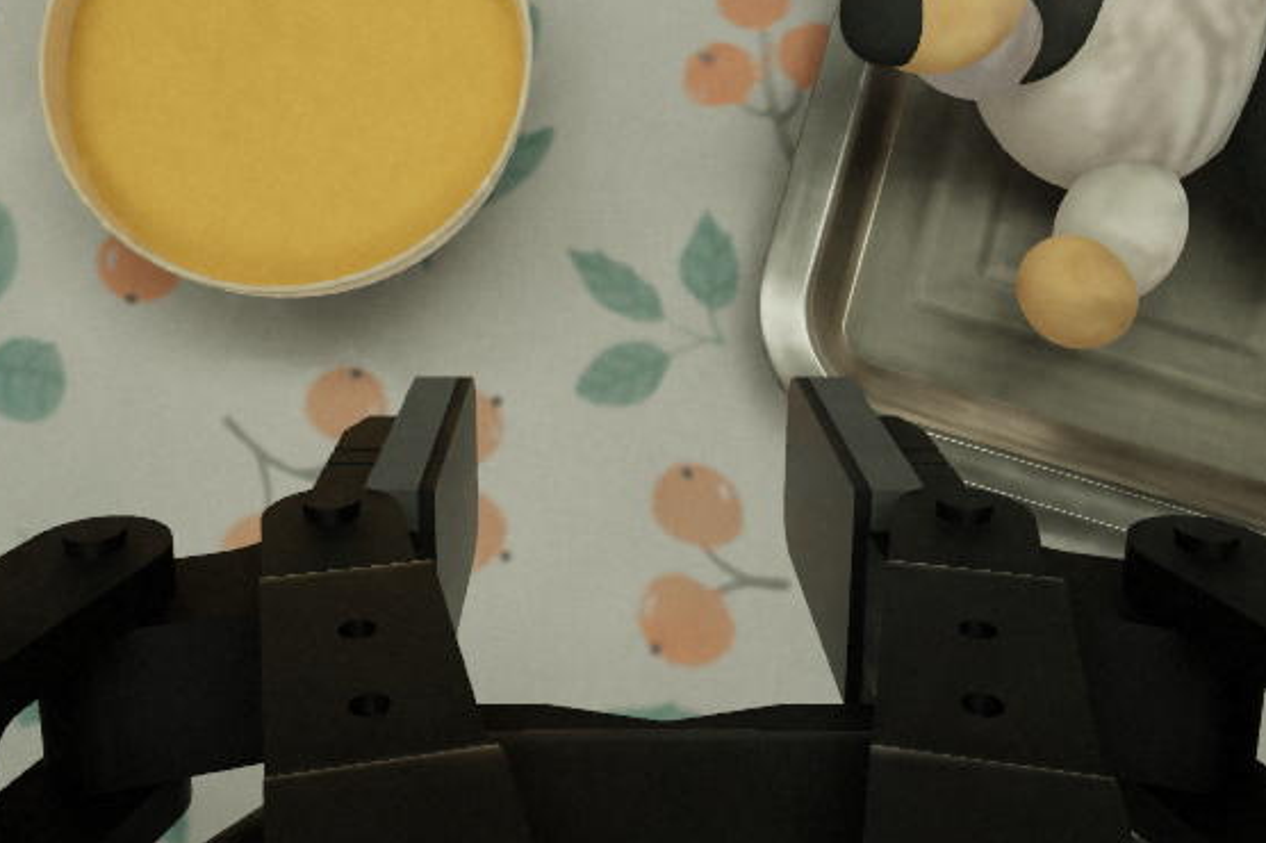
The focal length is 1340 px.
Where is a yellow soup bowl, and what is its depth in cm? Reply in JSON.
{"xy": [308, 28], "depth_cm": 32.4}
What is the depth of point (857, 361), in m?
0.350
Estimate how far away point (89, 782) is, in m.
0.108
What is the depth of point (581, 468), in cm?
34.8
